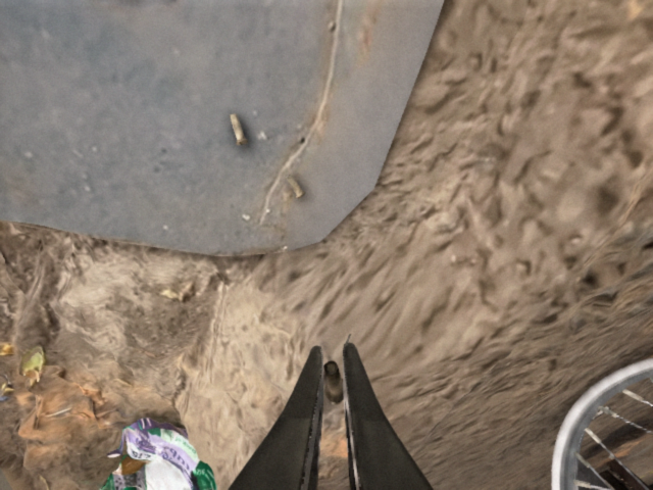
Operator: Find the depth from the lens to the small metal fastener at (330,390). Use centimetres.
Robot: Close to 10.1 cm.
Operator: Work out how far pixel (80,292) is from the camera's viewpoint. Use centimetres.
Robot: Approximately 25.1 cm.
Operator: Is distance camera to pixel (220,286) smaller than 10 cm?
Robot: No.
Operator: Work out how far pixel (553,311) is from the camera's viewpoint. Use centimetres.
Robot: It's about 20.0 cm away.
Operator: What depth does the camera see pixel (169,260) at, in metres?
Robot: Somewhere near 0.238 m.
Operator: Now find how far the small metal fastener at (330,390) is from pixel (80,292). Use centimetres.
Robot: It comes to 29.7 cm.
